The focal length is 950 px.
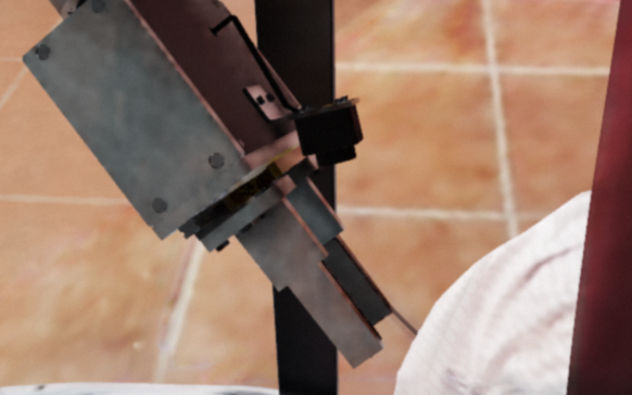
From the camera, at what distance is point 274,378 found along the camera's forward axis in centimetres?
156.2

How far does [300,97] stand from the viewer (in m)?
0.707

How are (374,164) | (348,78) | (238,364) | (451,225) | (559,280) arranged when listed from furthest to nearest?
(348,78)
(374,164)
(451,225)
(238,364)
(559,280)

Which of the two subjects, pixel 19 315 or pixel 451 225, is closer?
pixel 19 315

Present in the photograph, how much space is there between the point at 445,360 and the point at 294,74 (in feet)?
1.832

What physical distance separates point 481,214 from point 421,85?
0.531 meters

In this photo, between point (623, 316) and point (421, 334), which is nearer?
point (623, 316)

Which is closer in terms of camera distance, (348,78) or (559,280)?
(559,280)

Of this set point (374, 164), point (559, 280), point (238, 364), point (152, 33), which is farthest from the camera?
point (374, 164)

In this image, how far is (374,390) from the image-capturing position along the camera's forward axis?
1536 millimetres

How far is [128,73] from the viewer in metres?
0.329

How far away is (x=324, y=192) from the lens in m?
0.757

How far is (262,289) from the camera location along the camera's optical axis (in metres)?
1.739

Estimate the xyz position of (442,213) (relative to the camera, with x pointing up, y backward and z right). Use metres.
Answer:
(-0.032, -1.908, 0.254)

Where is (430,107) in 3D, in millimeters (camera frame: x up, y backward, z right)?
(212, -2239, 271)

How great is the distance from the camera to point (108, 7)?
0.327 m

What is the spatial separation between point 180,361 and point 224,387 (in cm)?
67.4

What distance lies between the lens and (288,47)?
68.4cm

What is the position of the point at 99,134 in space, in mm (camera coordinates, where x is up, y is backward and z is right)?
(23, -335, -77)

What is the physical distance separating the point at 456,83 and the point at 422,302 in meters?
0.802

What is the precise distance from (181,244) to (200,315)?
0.208 metres

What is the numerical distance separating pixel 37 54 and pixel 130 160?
50mm

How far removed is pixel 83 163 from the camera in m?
2.091
